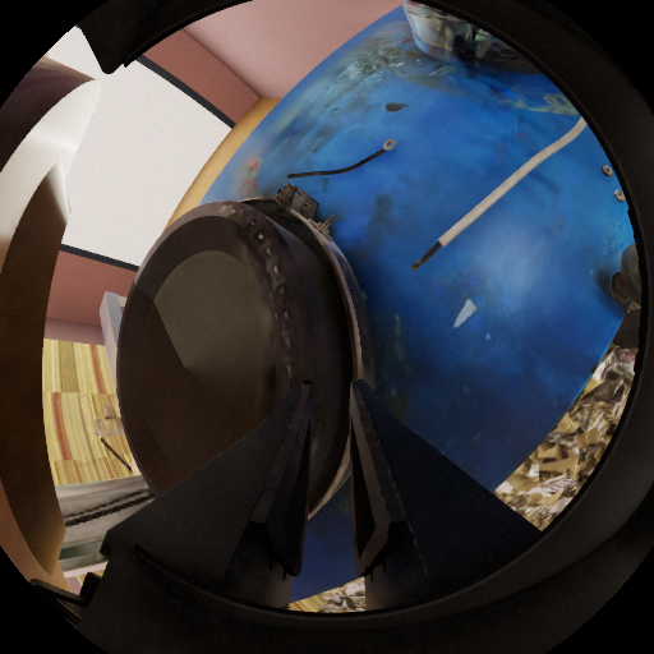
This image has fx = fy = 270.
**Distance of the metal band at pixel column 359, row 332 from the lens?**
14.8 cm.

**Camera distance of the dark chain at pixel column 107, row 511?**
Its depth is about 22.7 cm.

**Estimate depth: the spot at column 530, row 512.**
About 54.8 cm from the camera.

